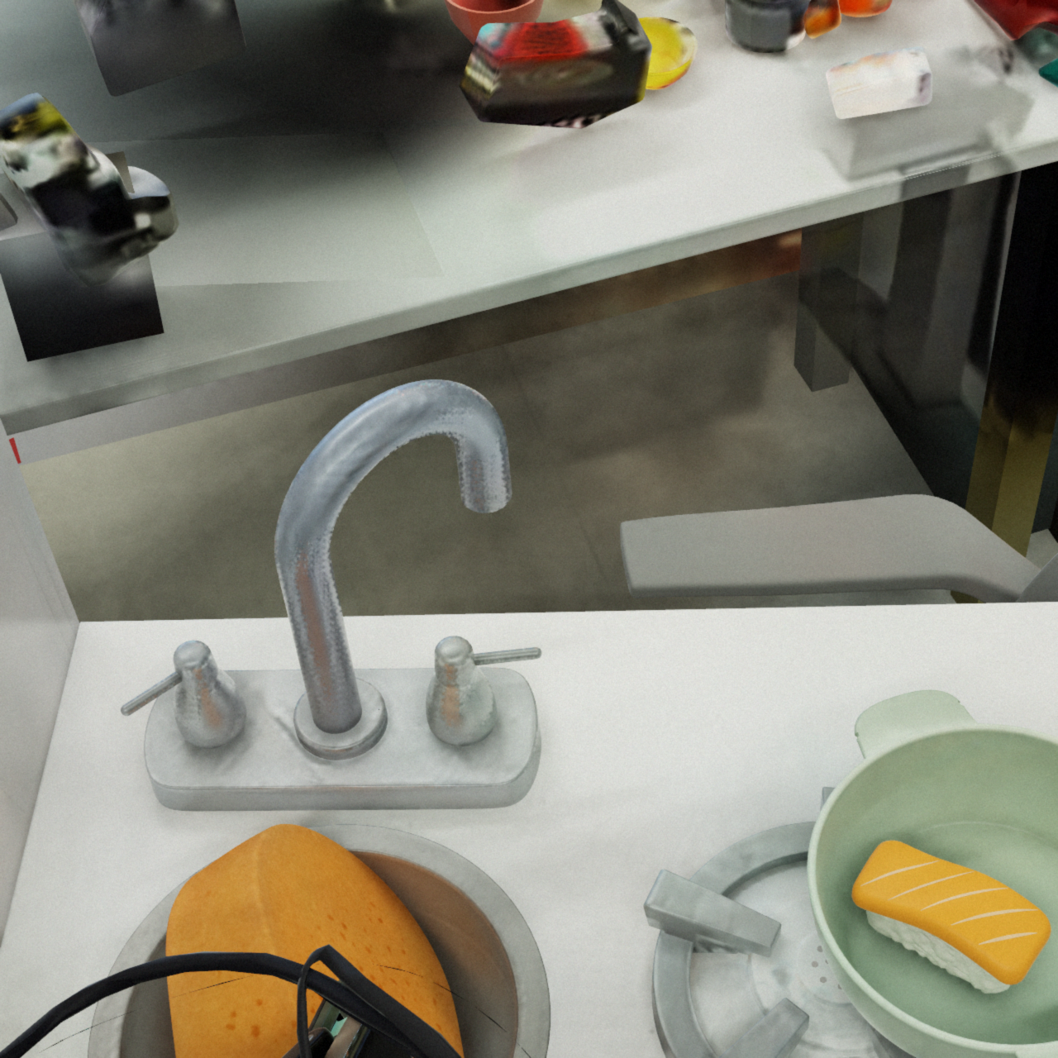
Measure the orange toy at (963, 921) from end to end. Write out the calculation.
Actual size ~ 6.2 cm
Opposite edges: (865, 864), (1033, 961)
Size in the image = sqrt((1033 - 865)**2 + (961 - 864)**2) = 194 px
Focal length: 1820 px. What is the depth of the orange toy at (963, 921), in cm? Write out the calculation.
Depth = focal length * actual size / size in the image = 1820 * 6.2 / 194 = 58.2 cm
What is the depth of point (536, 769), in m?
0.715
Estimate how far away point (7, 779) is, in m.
0.694
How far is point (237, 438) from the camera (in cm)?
205.7
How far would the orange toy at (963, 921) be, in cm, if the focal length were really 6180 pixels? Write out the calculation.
Depth = focal length * actual size / size in the image = 6180 * 6.2 / 194 = 197.5 cm
